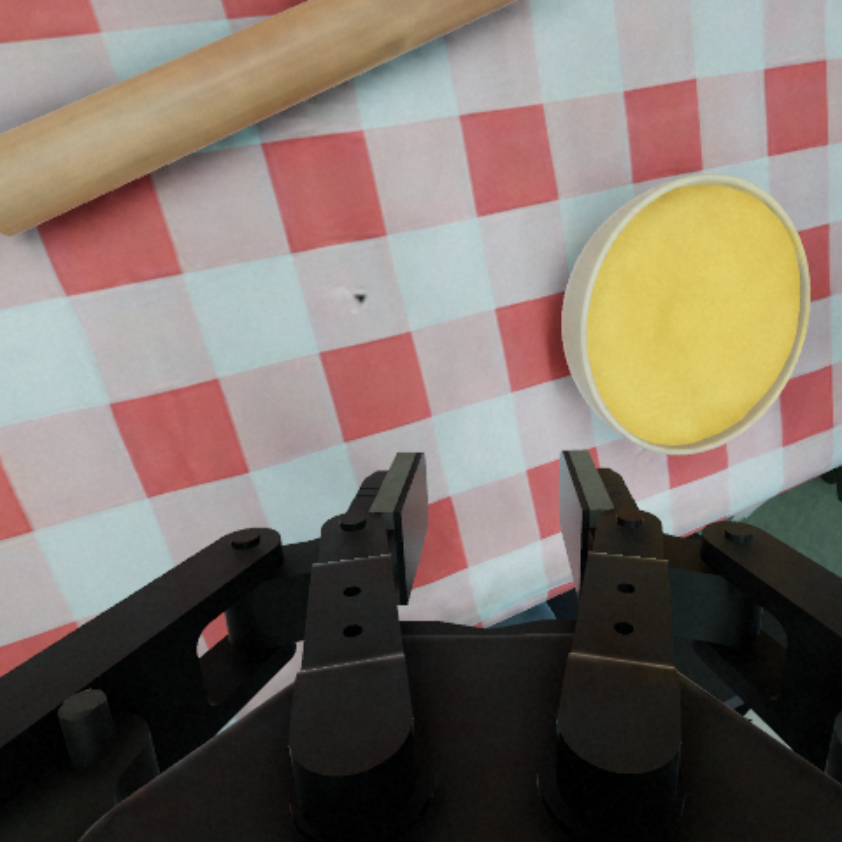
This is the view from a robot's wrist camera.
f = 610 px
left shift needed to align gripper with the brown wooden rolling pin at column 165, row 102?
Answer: yes
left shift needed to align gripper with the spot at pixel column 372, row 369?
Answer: yes
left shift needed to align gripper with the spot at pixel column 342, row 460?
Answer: yes
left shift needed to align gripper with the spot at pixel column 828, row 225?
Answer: no
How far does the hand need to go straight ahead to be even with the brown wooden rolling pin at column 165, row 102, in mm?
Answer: roughly 71 mm
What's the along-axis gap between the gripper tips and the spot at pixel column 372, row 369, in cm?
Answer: roughly 11.2 cm
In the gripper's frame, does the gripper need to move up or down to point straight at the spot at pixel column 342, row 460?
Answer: down
